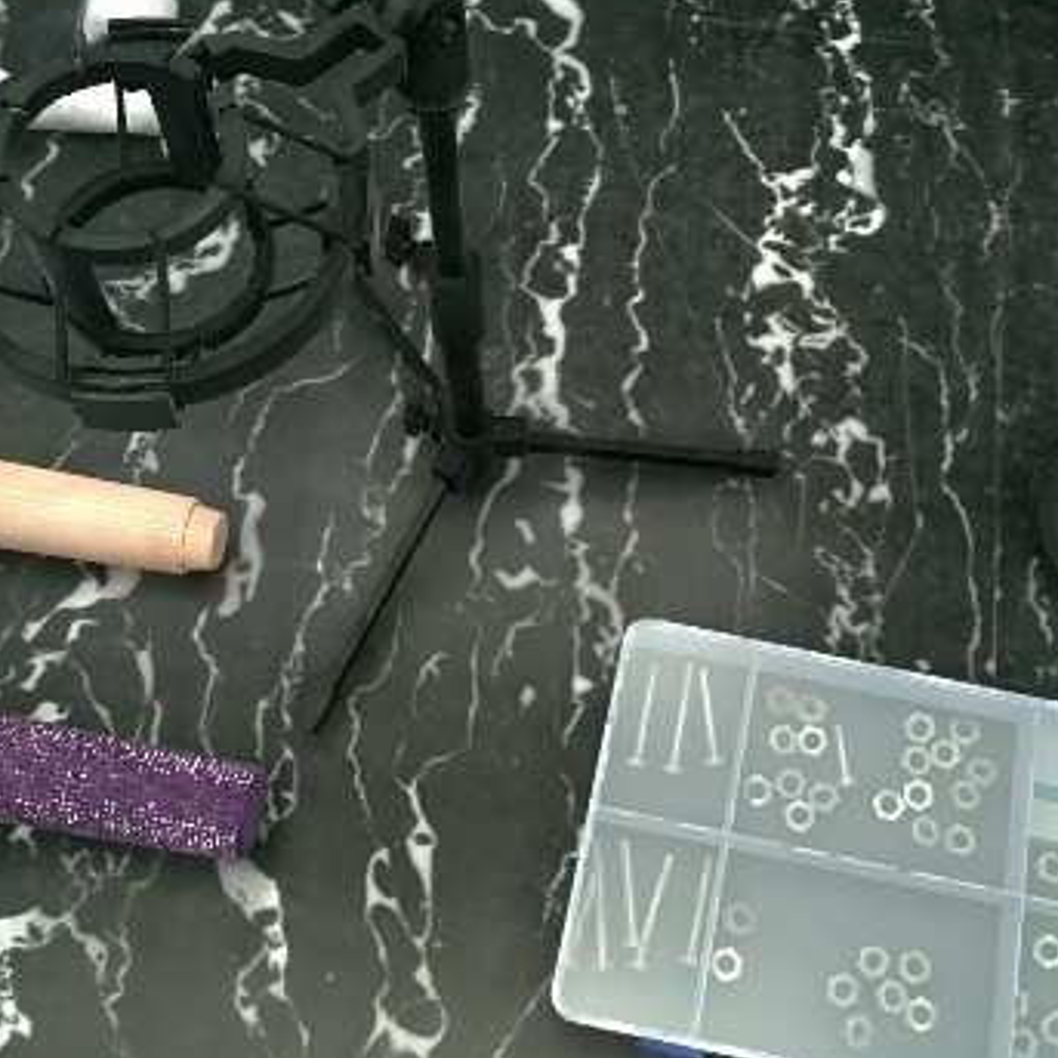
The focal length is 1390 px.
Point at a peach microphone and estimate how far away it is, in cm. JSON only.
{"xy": [109, 532], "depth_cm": 52.4}
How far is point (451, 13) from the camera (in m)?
0.33
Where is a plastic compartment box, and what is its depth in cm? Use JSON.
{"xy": [855, 794], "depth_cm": 50.0}
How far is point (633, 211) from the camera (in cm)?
62.6
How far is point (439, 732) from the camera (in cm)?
53.0
